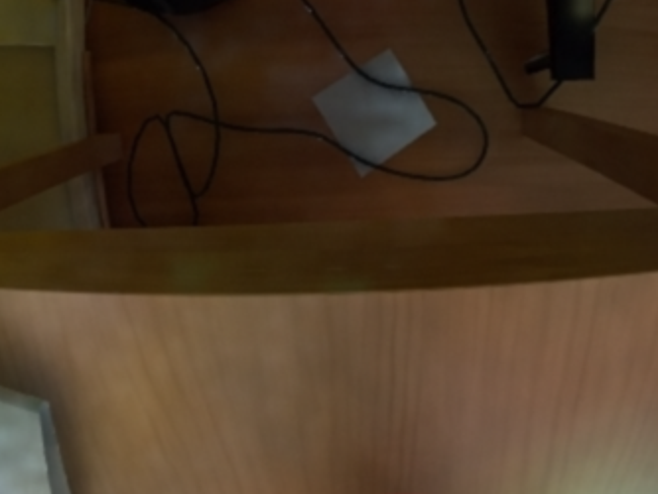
Looking at the surface at x=223, y=361 and the surface at x=207, y=119, the camera sits closer to the surface at x=223, y=361.
The distance from the camera to the napkin at x=367, y=132 is 84 cm.
The distance between the lens and the surface at x=52, y=158 is 67 cm.
Taking depth into account, the surface at x=207, y=119 and the napkin at x=367, y=132 are 30 cm apart.
